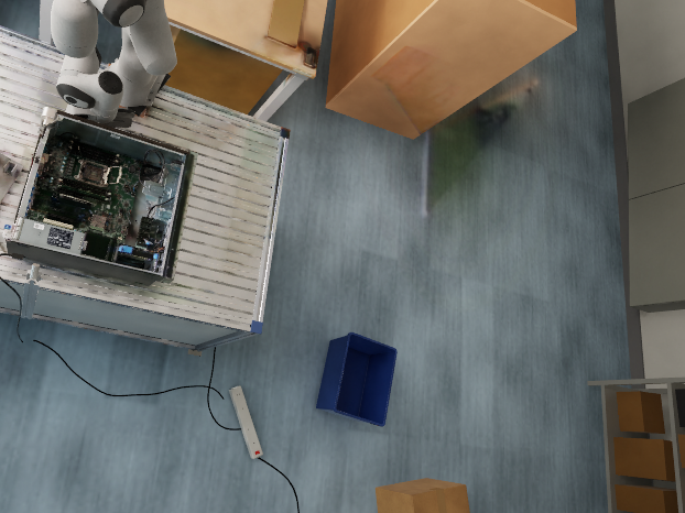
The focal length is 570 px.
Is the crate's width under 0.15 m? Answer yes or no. no
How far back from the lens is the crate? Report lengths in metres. about 2.99 m
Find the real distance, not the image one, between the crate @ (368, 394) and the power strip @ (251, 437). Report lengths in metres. about 0.68 m
